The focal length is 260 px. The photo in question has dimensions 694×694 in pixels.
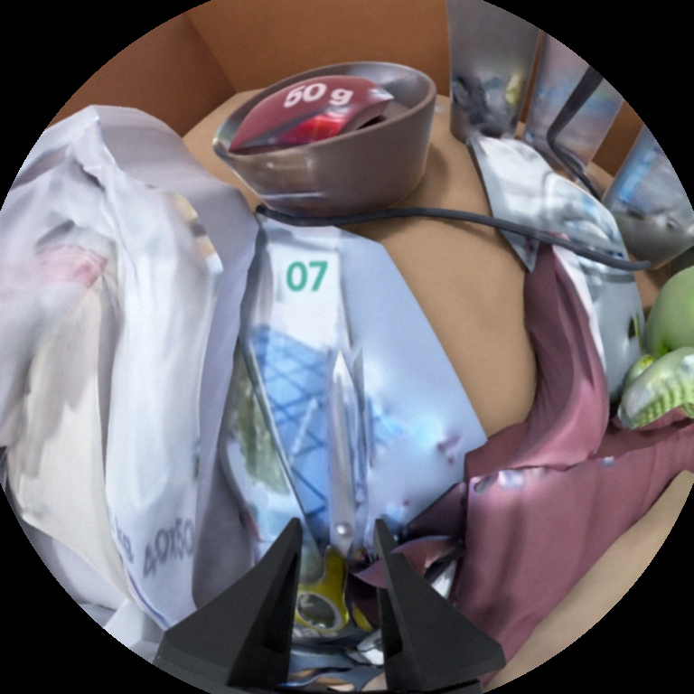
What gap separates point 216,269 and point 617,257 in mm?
214

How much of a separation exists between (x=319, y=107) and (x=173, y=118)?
38.8cm

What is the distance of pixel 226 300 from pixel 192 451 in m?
0.057

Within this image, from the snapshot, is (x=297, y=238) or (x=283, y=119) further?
(x=297, y=238)

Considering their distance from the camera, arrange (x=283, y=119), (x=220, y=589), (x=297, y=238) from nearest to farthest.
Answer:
(x=220, y=589) → (x=283, y=119) → (x=297, y=238)

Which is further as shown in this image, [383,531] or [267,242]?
[267,242]

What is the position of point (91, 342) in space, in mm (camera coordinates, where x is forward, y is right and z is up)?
(66, -102, 2)

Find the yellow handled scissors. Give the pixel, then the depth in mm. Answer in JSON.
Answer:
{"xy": [352, 438], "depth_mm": 104}

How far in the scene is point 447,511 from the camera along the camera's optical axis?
86 millimetres

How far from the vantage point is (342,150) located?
8.5 cm

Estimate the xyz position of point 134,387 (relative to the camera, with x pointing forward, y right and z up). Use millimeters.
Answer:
(61, -67, -13)

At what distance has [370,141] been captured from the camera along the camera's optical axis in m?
0.083

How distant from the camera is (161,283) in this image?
6.7 cm

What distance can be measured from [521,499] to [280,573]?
0.291ft

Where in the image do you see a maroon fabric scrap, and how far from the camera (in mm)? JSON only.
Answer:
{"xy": [562, 365], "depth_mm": 78}

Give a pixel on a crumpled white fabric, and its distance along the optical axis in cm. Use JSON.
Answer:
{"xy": [60, 399], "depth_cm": 6.1}

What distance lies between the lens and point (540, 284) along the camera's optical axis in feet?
0.318

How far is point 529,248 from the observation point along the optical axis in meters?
0.106

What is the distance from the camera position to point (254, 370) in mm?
124

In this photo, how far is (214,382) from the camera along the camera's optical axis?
8.4 centimetres
